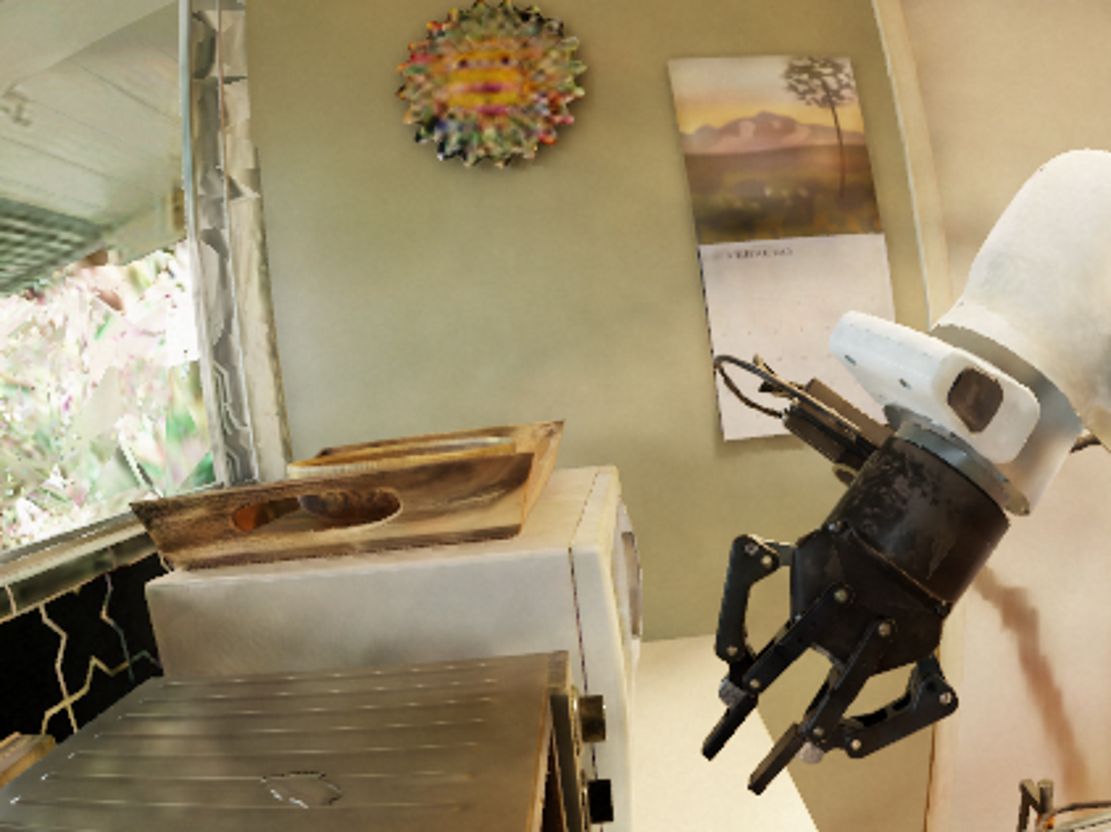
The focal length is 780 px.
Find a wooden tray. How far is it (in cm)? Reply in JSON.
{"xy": [269, 509], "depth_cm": 85.5}
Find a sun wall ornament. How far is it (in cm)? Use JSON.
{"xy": [467, 77], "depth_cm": 104.0}
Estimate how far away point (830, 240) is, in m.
1.091
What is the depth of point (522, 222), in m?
1.126
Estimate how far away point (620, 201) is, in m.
1.112
